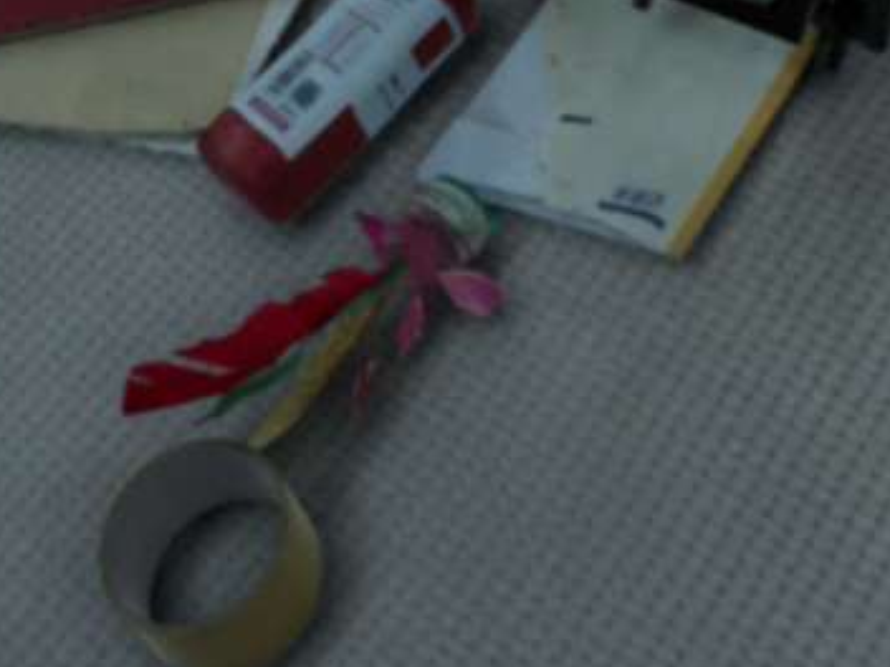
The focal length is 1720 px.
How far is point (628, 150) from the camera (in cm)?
80.9
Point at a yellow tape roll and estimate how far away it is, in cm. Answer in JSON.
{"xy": [175, 473], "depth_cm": 74.1}
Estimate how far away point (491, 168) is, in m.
0.824
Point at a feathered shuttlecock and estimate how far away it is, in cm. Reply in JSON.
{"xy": [433, 221], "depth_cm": 77.7}
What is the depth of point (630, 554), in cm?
70.9
